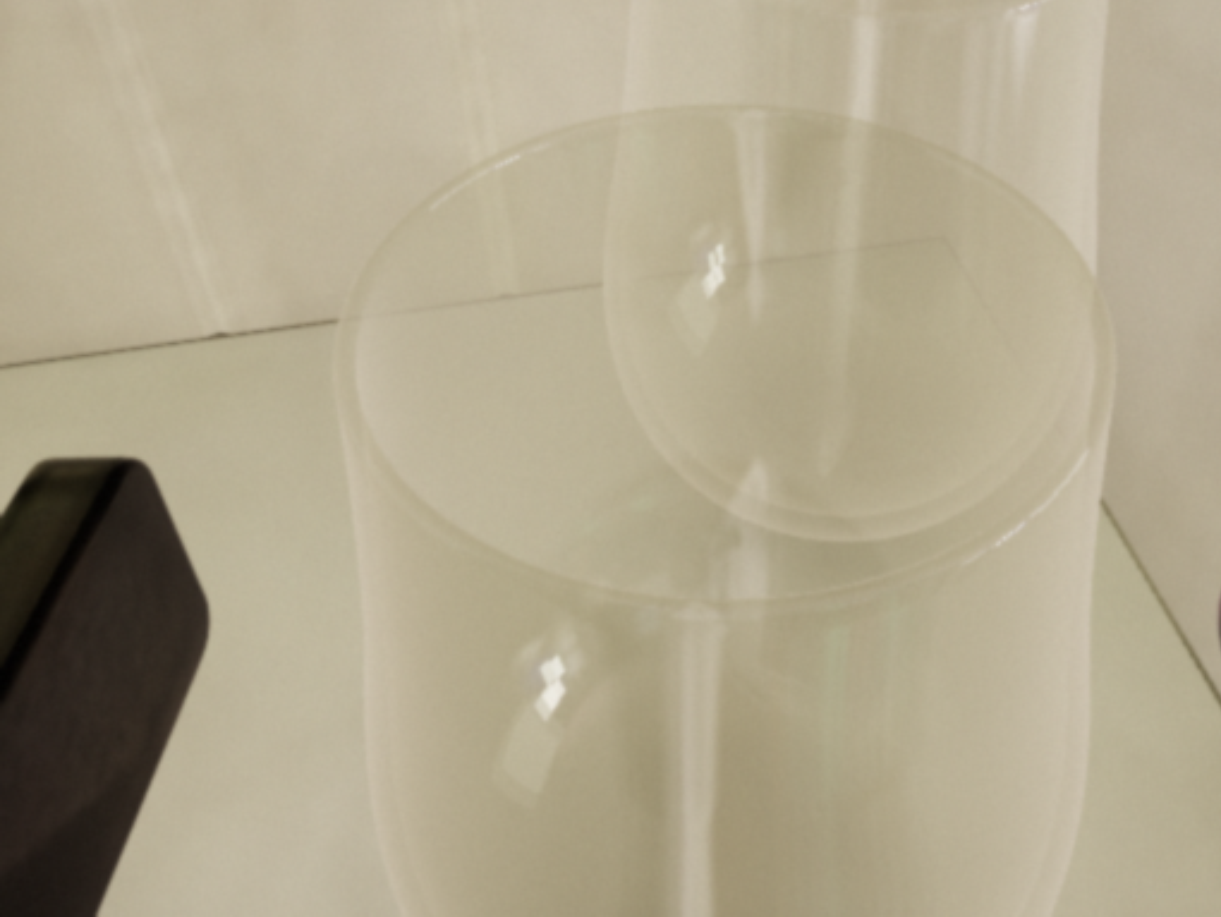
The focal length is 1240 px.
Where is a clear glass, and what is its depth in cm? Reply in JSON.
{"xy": [661, 453], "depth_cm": 18.7}
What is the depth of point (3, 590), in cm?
8.3
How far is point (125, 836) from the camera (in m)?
0.092
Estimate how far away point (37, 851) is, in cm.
8.1
